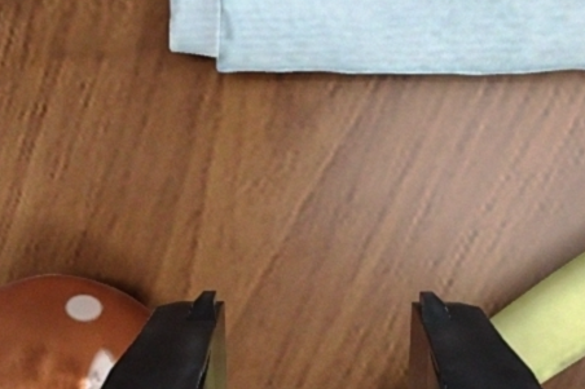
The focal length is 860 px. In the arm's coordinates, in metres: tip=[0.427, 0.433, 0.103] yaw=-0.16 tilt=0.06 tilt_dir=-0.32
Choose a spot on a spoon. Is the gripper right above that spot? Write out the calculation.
Spoon: at (533, 326)
Spot straight below the gripper: (298, 218)
Offset right in the image: about 0.061 m
Offset up in the image: about -0.025 m
Image right, in the arm's axes = (cos(yaw), sin(yaw)) = (cos(-0.16), sin(-0.16)) = (0.987, -0.159)
Image up, in the arm's axes = (-sin(yaw), cos(yaw)) = (0.159, 0.987)
Move = offset right * image right + offset up * image up = 0.061 * (0.987, -0.159) + (-0.025) * (0.159, 0.987) = (0.056, -0.034) m
Goal = tip + move = (0.427, 0.433) + (0.056, -0.034) = (0.483, 0.399) m
Distance to move = sqrt(0.056^2 + (-0.034)^2) = 0.066 m
Lined up (within 0.02 m)? 0.066 >= 0.02, so no
